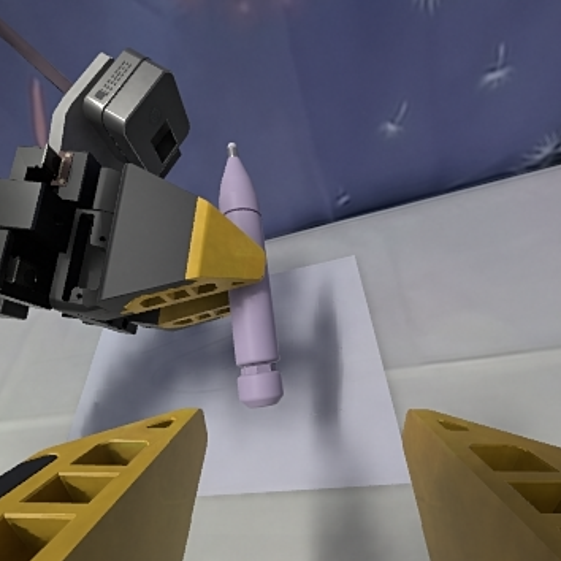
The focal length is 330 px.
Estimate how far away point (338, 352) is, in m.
0.271
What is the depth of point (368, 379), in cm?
25.0
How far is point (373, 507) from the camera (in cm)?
20.7
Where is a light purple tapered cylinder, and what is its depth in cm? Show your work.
Location: (252, 352)
Edges: (231, 320), (273, 315)
Size in pixels = sqrt((273 - 231)**2 + (320 - 315)**2) = 42 px
Physical size ~ 2.1 cm
Depth = focal length * physical size / size in pixels = 330 * 2.1 / 42 = 16.5 cm
